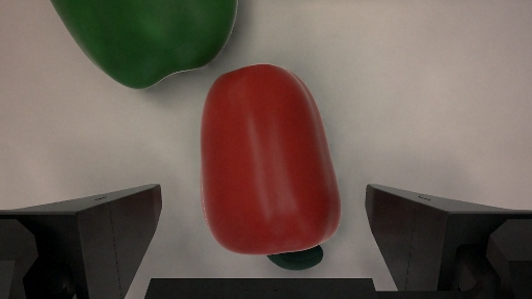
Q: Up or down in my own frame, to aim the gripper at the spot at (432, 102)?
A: up
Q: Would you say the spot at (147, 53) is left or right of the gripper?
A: left
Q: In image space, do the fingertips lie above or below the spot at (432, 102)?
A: below
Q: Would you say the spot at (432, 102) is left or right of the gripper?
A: right
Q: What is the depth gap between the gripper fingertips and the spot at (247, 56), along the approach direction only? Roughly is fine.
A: ~2 inches
